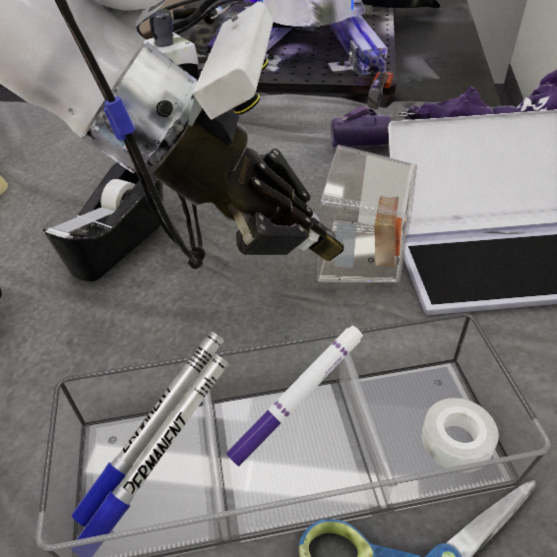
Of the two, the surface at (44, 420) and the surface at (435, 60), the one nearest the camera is the surface at (44, 420).
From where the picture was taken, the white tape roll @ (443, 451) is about 41 cm away.
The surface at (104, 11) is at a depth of 40 cm.
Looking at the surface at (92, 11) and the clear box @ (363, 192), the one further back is the clear box @ (363, 192).
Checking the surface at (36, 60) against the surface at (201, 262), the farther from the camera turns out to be the surface at (201, 262).
